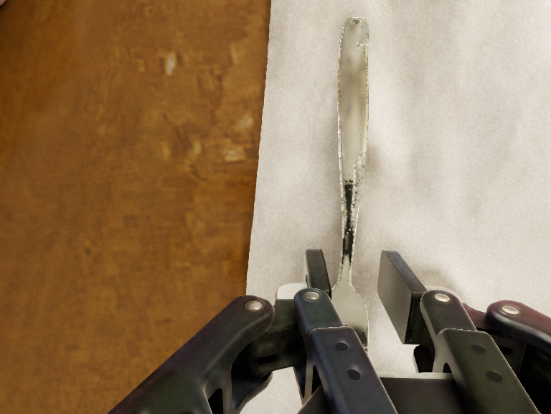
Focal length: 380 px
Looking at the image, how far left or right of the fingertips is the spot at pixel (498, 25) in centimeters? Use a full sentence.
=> The left/right gap between the gripper fingers and the spot at pixel (498, 25) measures 7cm to the right.
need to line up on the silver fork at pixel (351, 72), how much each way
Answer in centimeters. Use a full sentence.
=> The in-plane displacement between the gripper axis and the silver fork amounts to 0cm to the right and 8cm up.
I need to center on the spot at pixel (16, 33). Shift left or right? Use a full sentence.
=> The spot at pixel (16, 33) is positioned to the gripper's left.
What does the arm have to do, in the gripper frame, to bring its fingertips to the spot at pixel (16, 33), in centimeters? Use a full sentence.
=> The hand-frame displacement from the fingertips to the spot at pixel (16, 33) is 15cm to the left, 10cm up and 4cm forward.
